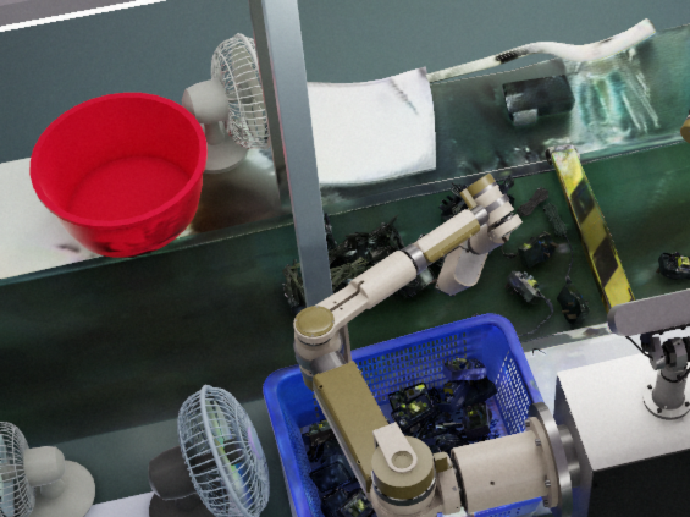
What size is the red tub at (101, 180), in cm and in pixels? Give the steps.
True size: about 34.9 cm
Edges: (64, 229), (185, 108)
Size in the image = sqrt((185 - 64)^2 + (229 - 108)^2) = 171 px
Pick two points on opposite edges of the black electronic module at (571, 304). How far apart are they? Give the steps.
True size: about 7.3 cm
Edges: (561, 291), (584, 320)
Size in the image = sqrt((584 - 561)^2 + (320 - 291)^2) = 37 px
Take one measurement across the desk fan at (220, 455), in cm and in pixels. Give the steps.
True size: about 19.9 cm
Edges: (149, 483), (260, 441)
Size in the image = sqrt((260 - 149)^2 + (483 - 441)^2) = 119 px
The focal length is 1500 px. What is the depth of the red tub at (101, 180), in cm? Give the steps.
Distance from the camera = focal length * true size / size in the image = 1500 * 34.9 / 171 = 306.1 cm
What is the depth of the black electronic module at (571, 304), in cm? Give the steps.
Distance from the camera = focal length * true size / size in the image = 1500 * 7.3 / 37 = 295.9 cm
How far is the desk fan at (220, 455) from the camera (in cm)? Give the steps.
Distance from the camera = focal length * true size / size in the image = 1500 * 19.9 / 119 = 250.8 cm
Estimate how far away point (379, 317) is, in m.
2.919
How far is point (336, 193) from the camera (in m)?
3.110
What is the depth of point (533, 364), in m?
2.828
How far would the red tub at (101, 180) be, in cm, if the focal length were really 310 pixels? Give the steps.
Distance from the camera = focal length * true size / size in the image = 310 * 34.9 / 171 = 63.3 cm
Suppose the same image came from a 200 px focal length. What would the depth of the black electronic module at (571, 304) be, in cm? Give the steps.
Distance from the camera = focal length * true size / size in the image = 200 * 7.3 / 37 = 39.5 cm
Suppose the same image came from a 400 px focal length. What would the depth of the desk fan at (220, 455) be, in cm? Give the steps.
Distance from the camera = focal length * true size / size in the image = 400 * 19.9 / 119 = 66.9 cm
